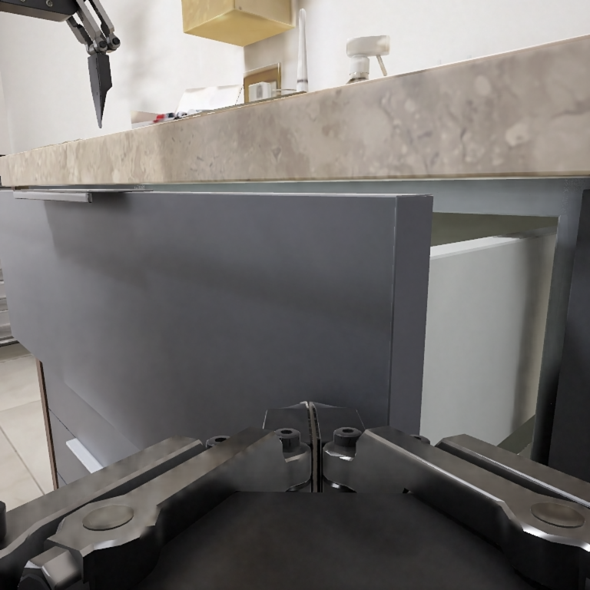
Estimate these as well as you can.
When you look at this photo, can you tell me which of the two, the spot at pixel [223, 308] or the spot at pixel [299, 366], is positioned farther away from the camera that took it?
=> The spot at pixel [223, 308].
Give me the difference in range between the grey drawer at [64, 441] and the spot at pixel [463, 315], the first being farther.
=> 0.772 m.
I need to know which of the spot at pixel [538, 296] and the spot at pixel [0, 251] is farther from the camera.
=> The spot at pixel [0, 251].
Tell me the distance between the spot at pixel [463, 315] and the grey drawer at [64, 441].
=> 0.992 m.
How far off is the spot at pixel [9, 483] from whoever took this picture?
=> 1.476 m.
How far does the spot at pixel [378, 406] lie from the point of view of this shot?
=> 0.139 m.
